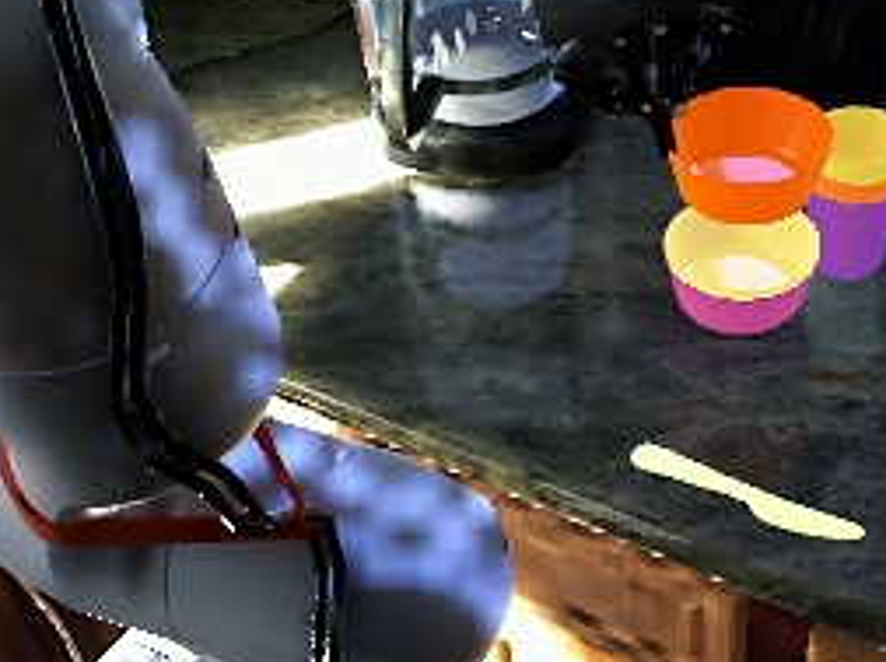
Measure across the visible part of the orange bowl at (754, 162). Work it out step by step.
Physical size ≈ 11.5 cm
Edges: (668, 155), (829, 155)
Apparent size = 829 − 668 = 161 px
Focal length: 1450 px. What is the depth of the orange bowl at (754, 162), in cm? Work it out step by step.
Distance from the camera = focal length × physical size ÷ apparent size = 1450 × 11.5 ÷ 161 = 103.6 cm
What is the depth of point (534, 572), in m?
1.16
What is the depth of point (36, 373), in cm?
46.2
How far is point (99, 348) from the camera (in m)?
0.46
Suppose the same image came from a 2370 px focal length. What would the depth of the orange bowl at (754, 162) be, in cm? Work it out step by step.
Distance from the camera = focal length × physical size ÷ apparent size = 2370 × 11.5 ÷ 161 = 169.3 cm
